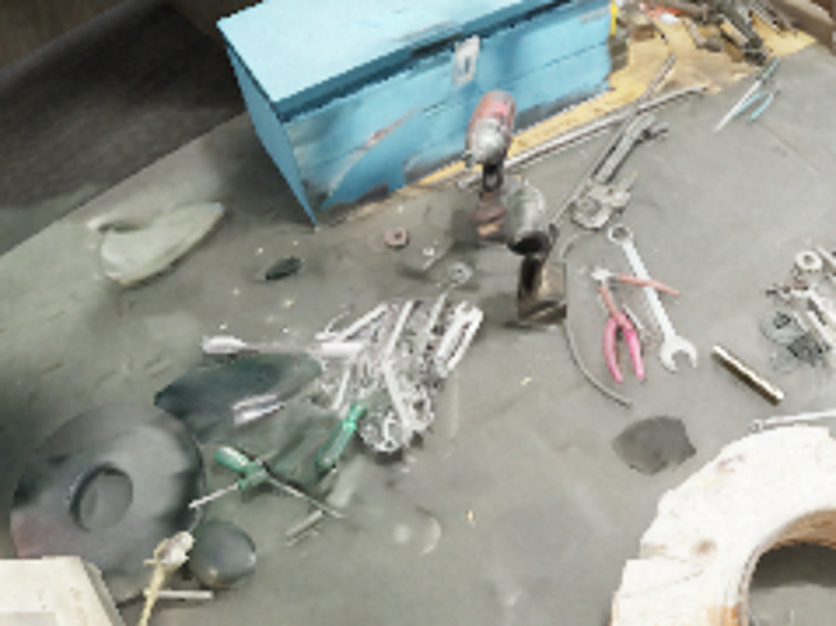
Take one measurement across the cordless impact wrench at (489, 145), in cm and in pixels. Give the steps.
Physical size ≈ 31.0 cm
Edge pixels: (489, 91), (489, 244)
Apparent size = 244 - 91 = 153 px
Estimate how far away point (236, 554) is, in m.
0.99
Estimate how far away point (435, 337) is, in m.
1.24
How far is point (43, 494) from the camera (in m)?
1.08
